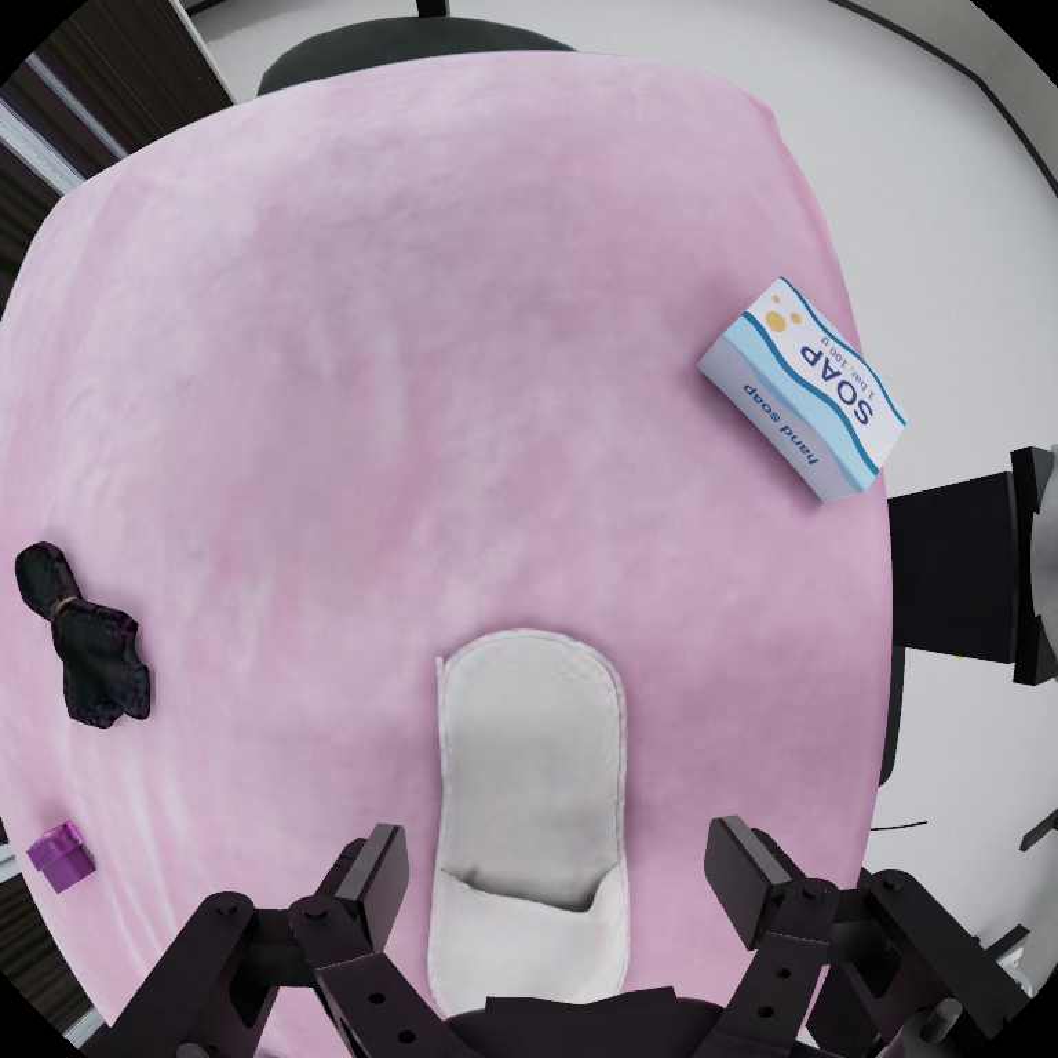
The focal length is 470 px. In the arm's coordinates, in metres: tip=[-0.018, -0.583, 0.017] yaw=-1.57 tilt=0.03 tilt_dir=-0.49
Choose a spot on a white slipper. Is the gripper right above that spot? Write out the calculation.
White slipper: at (526, 704)
Going straight down, the gripper lands at: (546, 750)
Offset right in the picture ≈ -0.008 m
Offset up in the picture ≈ 0.022 m
Picture right, in the arm's axes = (cos(yaw), sin(yaw)) = (cos(-1.57), sin(-1.57)) = (0.001, -1.000)
Picture up, in the arm's axes = (-sin(yaw), cos(yaw)) = (1.000, 0.001)
Move = offset right * picture right + offset up * picture up = -0.008 * (0.001, -1.000) + 0.022 * (1.000, 0.001) = (0.022, 0.008) m
New position = tip + move = (-0.018, -0.583) + (0.022, 0.008) = (0.004, -0.575) m
Length of the move = sqrt(0.022^2 + 0.008^2) = 0.023 m
Lined up (within 0.02 m)? 0.023 >= 0.02, so no
